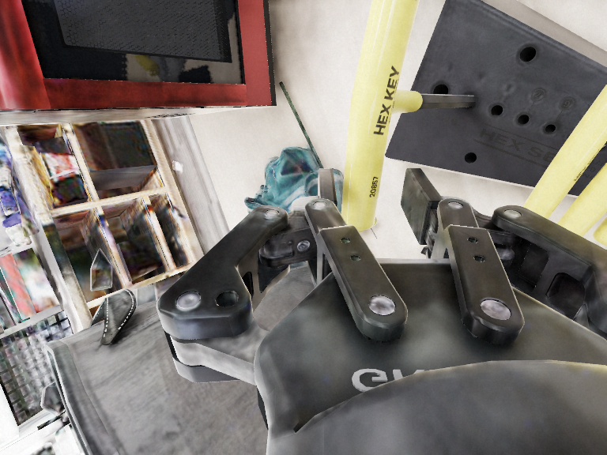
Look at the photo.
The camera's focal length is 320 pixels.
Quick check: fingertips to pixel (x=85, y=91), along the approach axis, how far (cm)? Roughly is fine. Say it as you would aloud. Twelve centimetres.
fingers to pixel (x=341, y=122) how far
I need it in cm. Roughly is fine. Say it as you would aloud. Twenty-three centimetres.
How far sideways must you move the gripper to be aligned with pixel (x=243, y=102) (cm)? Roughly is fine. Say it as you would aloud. Left: ten centimetres.
